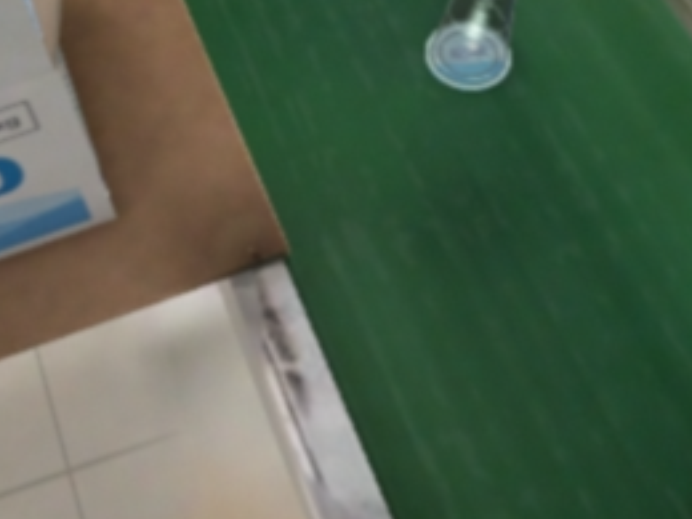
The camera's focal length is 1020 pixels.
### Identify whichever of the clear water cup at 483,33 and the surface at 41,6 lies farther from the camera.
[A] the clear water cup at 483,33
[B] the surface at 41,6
A

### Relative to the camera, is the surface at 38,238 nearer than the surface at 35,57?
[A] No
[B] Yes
A

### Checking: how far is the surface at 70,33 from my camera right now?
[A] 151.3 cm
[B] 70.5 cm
B

